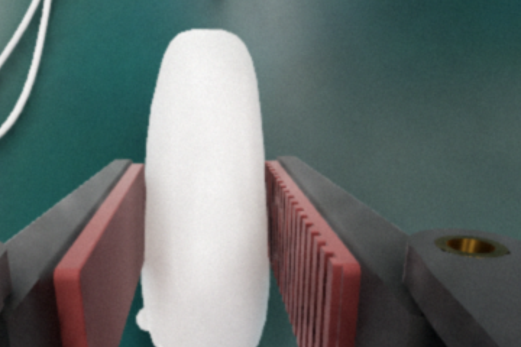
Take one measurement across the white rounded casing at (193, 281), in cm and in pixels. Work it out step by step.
Physical size ~ 2.9 cm
Edge pixels: (141, 279), (269, 286)
Size in the image = sqrt((269 - 141)**2 + (286 - 279)**2) = 128 px
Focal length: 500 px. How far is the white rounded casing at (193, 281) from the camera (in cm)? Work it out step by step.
Distance from the camera = focal length * physical size / size in the image = 500 * 2.9 / 128 = 11.3 cm
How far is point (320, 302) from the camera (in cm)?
6.4
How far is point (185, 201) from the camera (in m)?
0.100
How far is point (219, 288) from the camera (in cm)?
9.9
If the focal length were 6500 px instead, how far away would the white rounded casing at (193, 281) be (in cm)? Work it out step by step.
Distance from the camera = focal length * physical size / size in the image = 6500 * 2.9 / 128 = 147.3 cm
